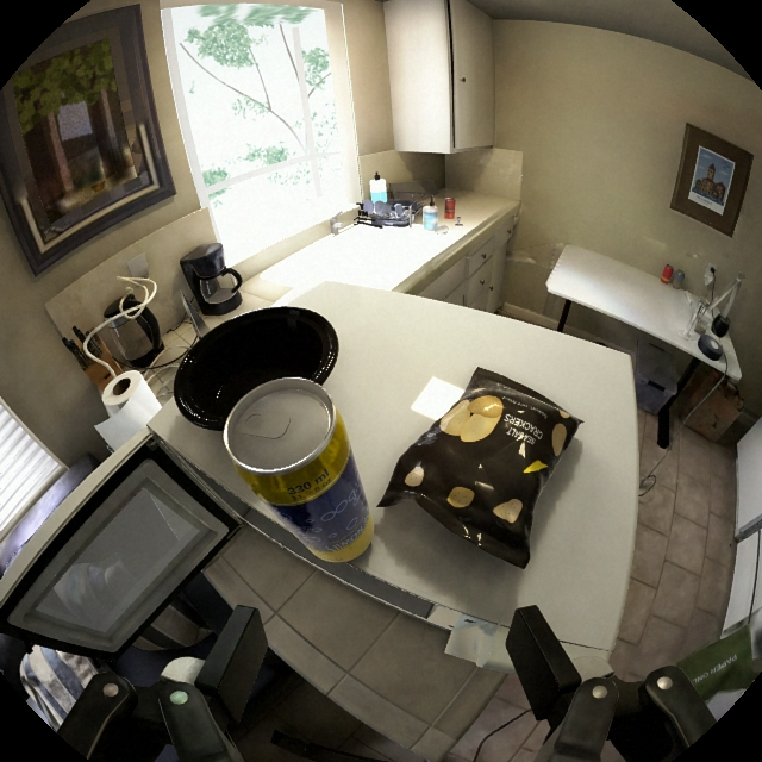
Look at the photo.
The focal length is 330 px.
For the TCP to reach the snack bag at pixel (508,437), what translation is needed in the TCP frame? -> The three-part move needed to put the fingertips on the snack bag at pixel (508,437) is 9.3 cm to the right, 3.0 cm up and 13.7 cm forward.
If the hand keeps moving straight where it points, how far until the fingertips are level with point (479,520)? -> Ignoring sideways offset, point (479,520) is ahead of the fingertips along the gripper's pointing direction by 9.8 cm.
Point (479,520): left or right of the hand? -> To bring the tool in line with point (479,520), nudge it right.
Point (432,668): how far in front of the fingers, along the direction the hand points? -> The approach depth from the fingertips to point (432,668) is about 23.0 cm.
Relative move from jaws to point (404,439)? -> The gripper-frame move from the fingertips to point (404,439) is 1.9 cm to the right, 1.3 cm up and 20.1 cm forward.
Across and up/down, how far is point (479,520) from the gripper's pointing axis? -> To center point (479,520) on the tool axis, the gripper moves 6.2 cm to the right and 1.7 cm down.
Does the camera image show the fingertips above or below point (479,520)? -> The fingertips appear below point (479,520) in the camera image.
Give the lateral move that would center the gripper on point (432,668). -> The sideways correction needed to align the end effector with point (432,668) is 7.5 cm to the right.
